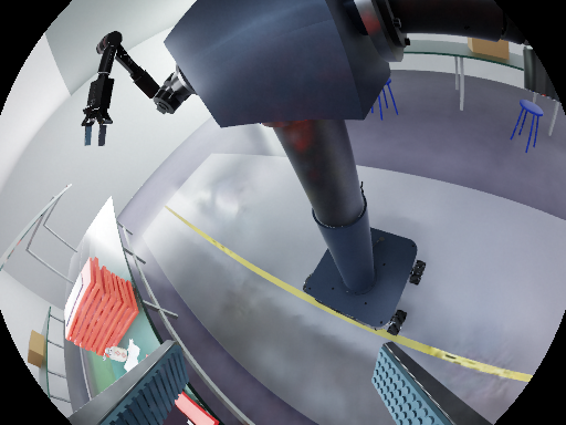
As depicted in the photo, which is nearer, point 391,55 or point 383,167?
point 391,55

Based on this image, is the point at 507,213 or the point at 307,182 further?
the point at 507,213

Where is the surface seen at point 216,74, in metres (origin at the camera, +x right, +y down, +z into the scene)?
(-0.107, -0.220, 0.266)

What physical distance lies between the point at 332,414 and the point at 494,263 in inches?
52.42

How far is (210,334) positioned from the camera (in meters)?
1.336

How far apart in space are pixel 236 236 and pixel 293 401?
1453 millimetres

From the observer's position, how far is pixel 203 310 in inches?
59.19

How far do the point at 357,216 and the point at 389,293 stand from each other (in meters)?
0.587

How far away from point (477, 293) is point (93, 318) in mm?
2010

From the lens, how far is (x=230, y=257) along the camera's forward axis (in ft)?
5.753

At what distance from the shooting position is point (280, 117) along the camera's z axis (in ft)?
0.927

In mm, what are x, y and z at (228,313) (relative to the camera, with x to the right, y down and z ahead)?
(-417, 772, 1404)

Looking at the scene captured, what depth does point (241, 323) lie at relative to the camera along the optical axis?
51.70 inches

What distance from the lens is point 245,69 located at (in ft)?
0.759

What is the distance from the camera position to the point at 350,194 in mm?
441

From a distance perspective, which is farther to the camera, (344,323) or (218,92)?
(344,323)

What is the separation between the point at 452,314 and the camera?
782 millimetres
